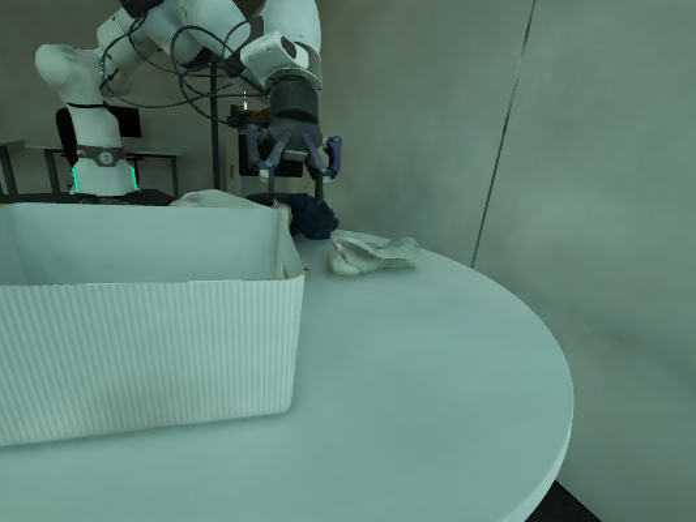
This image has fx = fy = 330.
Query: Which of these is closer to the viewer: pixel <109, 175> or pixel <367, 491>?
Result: Pixel <367, 491>.
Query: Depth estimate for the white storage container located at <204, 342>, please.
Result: ~30.1 cm.
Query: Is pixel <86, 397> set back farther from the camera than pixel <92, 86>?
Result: No.
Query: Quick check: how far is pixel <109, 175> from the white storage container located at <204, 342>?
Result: ~93.2 cm.
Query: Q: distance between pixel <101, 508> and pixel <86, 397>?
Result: ~9.1 cm.
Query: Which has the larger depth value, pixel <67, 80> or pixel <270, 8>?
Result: Pixel <67, 80>.
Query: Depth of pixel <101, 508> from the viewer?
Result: ~25.4 cm.
